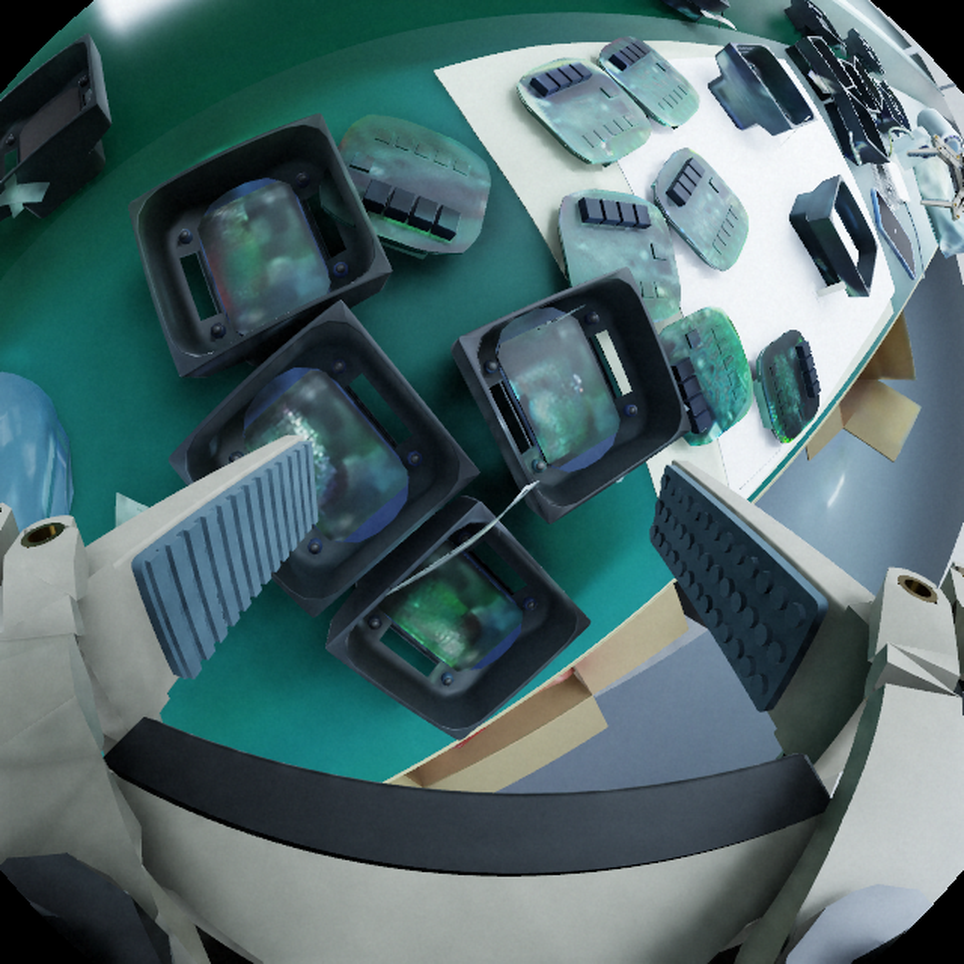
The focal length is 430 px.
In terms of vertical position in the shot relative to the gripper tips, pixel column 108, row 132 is further up.
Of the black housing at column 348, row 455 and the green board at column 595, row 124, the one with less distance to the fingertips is the black housing.
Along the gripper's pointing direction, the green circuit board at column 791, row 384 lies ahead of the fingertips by 185 mm.
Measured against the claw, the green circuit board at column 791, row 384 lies right.
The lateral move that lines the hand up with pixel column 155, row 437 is 167 mm to the left.
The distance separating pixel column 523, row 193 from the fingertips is 190 mm.
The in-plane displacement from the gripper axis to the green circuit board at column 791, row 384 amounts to 239 mm to the right and 14 mm up.
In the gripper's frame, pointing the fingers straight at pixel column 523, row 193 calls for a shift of 19 mm to the right and 118 mm up.
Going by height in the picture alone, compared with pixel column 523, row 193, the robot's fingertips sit lower.
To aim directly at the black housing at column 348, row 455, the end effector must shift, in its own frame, down.
